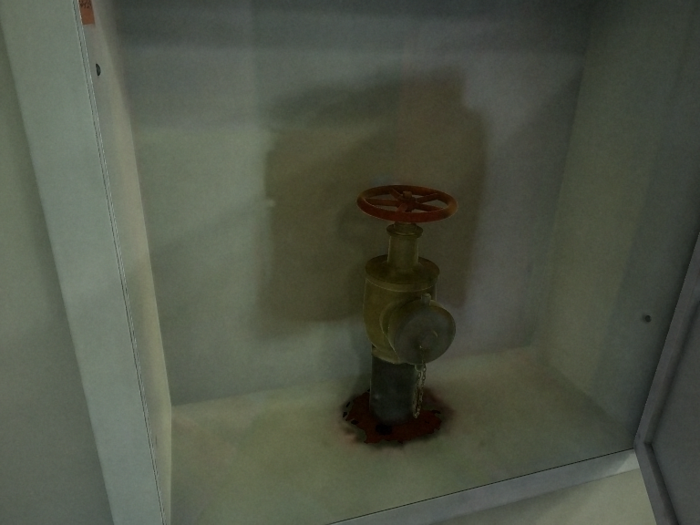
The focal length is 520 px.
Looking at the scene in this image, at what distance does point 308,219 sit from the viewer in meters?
0.762

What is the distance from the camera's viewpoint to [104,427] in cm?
48.3

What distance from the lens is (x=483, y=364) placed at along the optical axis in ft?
3.089

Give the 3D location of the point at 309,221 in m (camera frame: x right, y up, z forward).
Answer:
(-0.060, 0.060, 0.764)

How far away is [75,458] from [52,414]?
0.057 m

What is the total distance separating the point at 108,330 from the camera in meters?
0.448

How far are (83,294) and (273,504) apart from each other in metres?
0.376

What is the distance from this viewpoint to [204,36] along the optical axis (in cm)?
62.9

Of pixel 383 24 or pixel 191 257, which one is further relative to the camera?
pixel 191 257

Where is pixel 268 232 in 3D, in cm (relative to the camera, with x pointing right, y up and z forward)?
(-11.8, 4.3, 75.2)

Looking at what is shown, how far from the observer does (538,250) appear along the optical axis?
91.5 centimetres

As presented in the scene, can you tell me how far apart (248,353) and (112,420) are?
1.125 feet

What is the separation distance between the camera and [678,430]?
0.630 m

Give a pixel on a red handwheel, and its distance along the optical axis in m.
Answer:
(449,200), 0.676 m

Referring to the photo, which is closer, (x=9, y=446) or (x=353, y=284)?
(x=9, y=446)

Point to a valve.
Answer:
[393,323]

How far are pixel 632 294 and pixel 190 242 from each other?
2.094 ft

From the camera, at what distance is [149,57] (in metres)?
0.620
